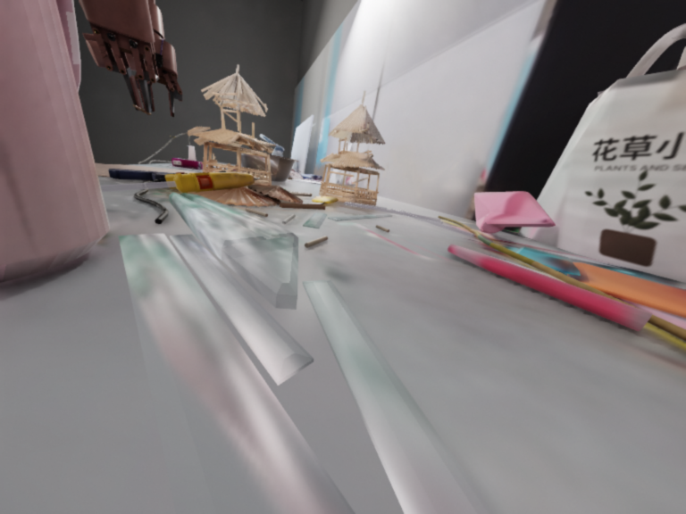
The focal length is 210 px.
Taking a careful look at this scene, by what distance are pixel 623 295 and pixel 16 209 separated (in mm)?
406

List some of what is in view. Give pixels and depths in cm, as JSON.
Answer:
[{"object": "large wooden stick pagoda model", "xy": [242, 98], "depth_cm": 63.0}, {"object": "clear flat sheet", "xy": [253, 258], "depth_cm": 11.8}, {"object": "clear flat strip", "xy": [194, 348], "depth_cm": 6.8}, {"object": "blue cutter", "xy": [120, 172], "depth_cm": 34.7}]

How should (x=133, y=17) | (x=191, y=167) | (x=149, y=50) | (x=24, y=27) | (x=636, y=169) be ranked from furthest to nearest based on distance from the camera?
(x=191, y=167) → (x=149, y=50) → (x=133, y=17) → (x=636, y=169) → (x=24, y=27)

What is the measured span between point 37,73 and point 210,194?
247mm

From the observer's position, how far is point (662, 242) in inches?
12.46

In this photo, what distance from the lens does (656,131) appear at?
31.0 cm

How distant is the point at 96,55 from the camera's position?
674 mm

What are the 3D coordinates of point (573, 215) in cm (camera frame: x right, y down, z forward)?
(44.0, -7.9, 39.8)

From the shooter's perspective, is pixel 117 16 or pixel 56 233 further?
pixel 117 16

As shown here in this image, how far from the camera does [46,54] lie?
83 mm

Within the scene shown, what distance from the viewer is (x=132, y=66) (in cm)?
74.1

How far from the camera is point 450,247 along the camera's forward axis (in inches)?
9.25

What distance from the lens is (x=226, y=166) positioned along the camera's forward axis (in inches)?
22.24

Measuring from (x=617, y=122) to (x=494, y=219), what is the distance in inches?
9.02

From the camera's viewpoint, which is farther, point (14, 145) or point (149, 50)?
point (149, 50)

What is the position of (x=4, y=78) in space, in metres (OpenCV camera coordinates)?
(-0.117, -0.062, 0.072)

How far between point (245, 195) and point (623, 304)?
0.42 metres

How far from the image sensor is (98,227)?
11.2 cm
